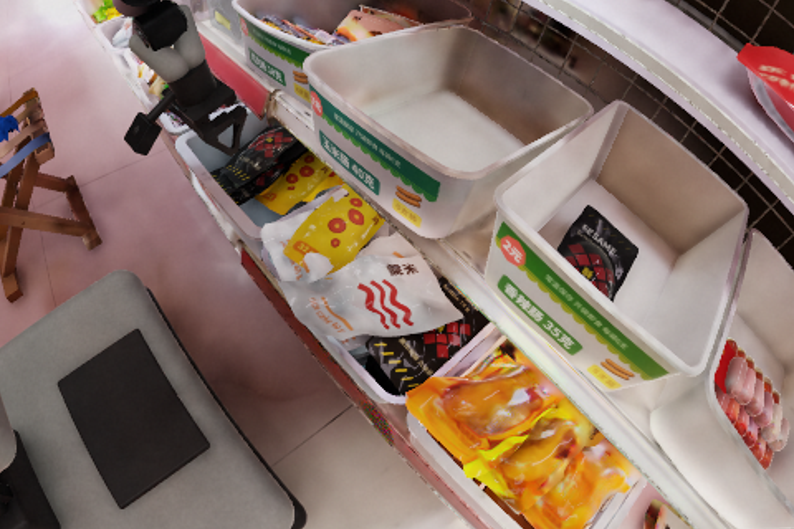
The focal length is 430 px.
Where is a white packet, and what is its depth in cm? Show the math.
Position in the image: (399, 288)
Edge pixels: (290, 305), (441, 289)
Apparent size = sqrt((441 - 290)^2 + (305 - 289)^2) = 152 px
Real size: about 17.7 cm
Distance from the camera = focal length * real size / apparent size = 430 * 17.7 / 152 = 50.1 cm
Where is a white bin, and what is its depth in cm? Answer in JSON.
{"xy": [449, 103], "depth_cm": 52.3}
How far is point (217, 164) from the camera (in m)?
0.674
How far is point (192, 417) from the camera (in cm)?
47.4
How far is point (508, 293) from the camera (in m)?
0.350
